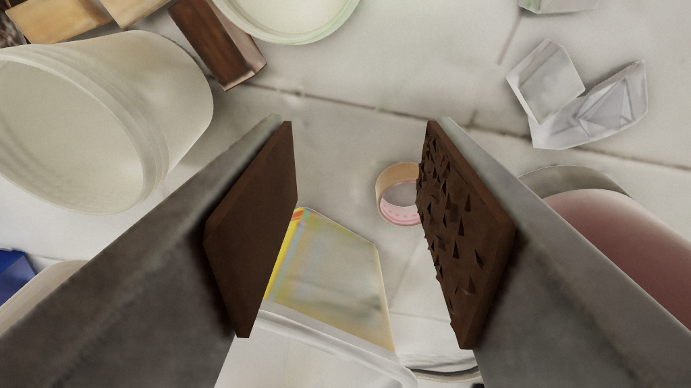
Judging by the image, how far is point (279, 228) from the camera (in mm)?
69

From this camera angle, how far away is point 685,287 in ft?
0.29

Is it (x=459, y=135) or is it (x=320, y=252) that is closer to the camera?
(x=459, y=135)

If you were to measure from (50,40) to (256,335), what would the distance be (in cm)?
19.7

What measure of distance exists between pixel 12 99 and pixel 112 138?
0.04m

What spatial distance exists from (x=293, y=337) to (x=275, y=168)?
7.4 centimetres

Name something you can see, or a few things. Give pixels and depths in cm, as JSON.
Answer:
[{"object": "crumpled paper", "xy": [611, 104], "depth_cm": 13.0}, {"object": "off-white plastic container", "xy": [65, 100], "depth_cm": 12.1}, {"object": "tape roll", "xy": [397, 217], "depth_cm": 16.5}]

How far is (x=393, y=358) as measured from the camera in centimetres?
13.3

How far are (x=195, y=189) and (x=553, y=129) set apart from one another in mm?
153

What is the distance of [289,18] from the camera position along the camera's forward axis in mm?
120

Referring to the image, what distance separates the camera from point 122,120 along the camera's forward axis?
0.09 metres

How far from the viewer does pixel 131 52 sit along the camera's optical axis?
0.344ft

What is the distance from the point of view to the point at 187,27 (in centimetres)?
11.2

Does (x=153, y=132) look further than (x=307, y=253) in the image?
No

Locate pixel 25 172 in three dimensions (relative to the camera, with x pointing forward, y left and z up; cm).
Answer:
(10.6, 11.2, 0.8)

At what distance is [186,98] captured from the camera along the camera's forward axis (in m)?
0.12

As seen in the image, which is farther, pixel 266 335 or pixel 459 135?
pixel 266 335

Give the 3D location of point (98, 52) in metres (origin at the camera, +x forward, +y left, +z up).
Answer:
(0.094, 0.077, 0.044)
